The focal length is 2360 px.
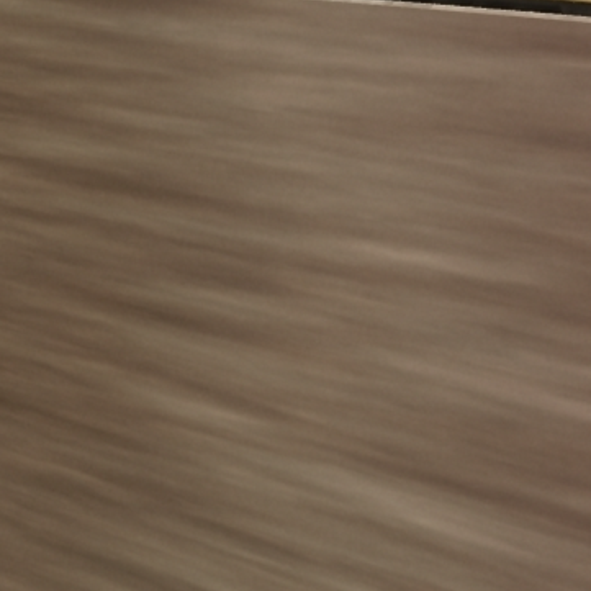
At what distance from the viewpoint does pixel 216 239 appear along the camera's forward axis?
0.72 m

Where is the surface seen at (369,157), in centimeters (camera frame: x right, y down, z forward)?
(2.1, -3.9, 66.4)

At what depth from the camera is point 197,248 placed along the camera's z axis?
73.4 centimetres

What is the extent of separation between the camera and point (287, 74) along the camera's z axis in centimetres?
68.0

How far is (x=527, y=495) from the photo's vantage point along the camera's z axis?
65.4 centimetres

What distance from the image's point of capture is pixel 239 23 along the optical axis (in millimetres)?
689

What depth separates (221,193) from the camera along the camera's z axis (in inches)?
28.24

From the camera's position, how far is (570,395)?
63.1cm

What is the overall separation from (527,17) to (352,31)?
0.07 m

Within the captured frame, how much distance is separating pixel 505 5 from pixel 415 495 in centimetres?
14.7

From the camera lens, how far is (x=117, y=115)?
0.74 meters

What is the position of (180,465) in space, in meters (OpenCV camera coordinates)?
(-0.038, 0.056, 0.773)

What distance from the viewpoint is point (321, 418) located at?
0.71 m

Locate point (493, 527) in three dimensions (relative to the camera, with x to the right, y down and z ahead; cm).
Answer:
(5.6, 6.6, 66.9)

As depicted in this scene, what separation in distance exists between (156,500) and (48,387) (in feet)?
0.20

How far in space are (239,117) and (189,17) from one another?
0.112ft
